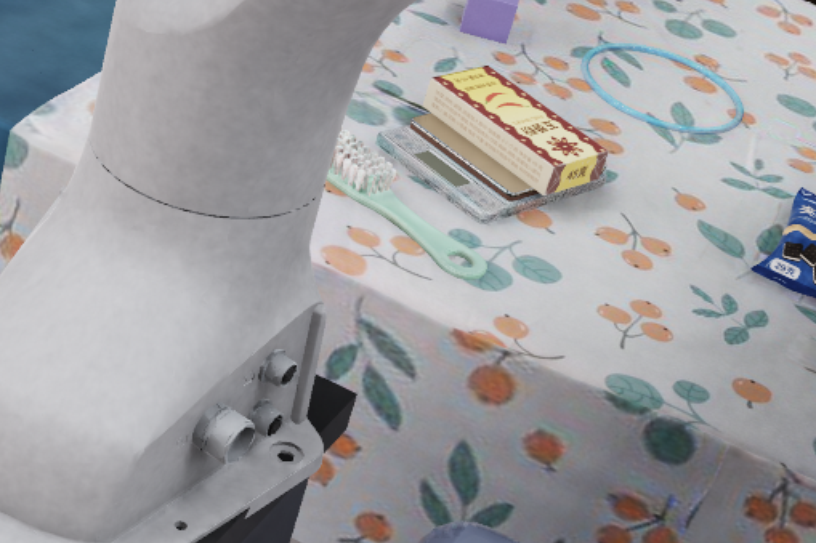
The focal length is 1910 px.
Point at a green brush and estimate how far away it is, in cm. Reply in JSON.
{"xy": [350, 156], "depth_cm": 120.6}
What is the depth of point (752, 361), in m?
1.183
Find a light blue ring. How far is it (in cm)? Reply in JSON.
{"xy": [643, 48], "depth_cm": 152.8}
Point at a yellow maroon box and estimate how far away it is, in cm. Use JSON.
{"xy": [468, 106], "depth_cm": 127.3}
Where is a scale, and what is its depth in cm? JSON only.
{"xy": [444, 175], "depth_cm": 124.3}
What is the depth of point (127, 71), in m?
0.833
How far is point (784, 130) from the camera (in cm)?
148.8
